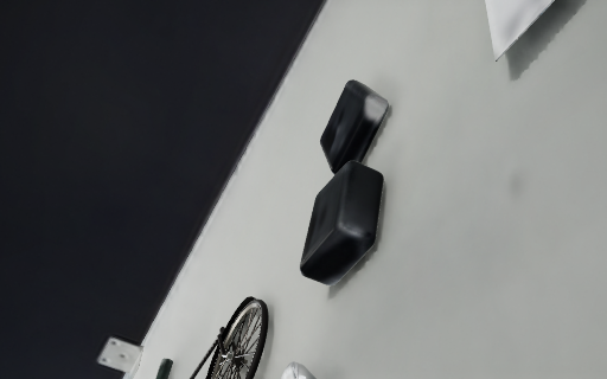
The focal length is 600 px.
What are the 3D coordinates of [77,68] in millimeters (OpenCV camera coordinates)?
(-194, -104, 515)

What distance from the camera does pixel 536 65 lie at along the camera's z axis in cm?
17.7

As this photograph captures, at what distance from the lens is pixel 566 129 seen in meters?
0.153

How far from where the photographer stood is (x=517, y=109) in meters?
0.177

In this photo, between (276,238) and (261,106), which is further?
(261,106)

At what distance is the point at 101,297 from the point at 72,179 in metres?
0.152

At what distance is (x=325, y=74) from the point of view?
0.406 meters

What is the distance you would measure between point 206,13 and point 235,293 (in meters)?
0.237

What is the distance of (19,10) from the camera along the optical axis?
486 millimetres

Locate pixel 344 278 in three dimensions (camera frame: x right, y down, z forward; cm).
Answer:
(1.7, 3.7, 24.5)

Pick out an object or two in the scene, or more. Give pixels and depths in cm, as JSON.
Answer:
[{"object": "black box", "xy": [346, 232], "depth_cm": 22.4}, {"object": "black bicycle model", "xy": [243, 308], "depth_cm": 34.2}]

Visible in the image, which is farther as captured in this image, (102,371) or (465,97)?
(102,371)

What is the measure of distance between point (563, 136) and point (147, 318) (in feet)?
1.958

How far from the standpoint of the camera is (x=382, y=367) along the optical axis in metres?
0.191

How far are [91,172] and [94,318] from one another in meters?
0.192

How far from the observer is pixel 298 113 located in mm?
436

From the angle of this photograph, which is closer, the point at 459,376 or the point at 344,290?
the point at 459,376

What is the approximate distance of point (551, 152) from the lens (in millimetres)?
155
